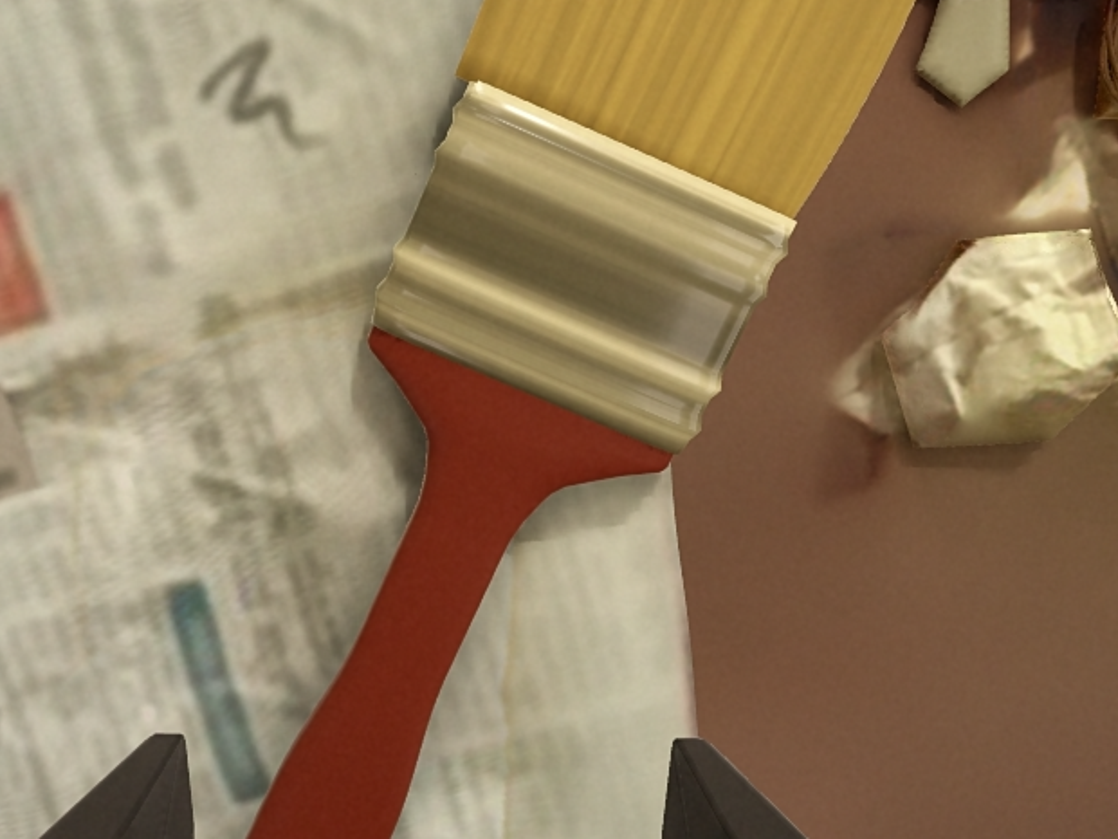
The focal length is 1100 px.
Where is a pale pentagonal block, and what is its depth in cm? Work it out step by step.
Position in the image: (974, 24)
Edges: (932, 26), (1009, 53)
Span in pixels = √((1009 − 932)² + (53 − 26)²) = 82 px
Actual span ≈ 6.4 cm
Depth = focal length × actual span / span in pixels = 1100 × 6.4 / 82 = 85.9 cm
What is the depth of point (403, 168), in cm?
17.8
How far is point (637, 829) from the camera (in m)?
0.20
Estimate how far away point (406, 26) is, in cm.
17.4
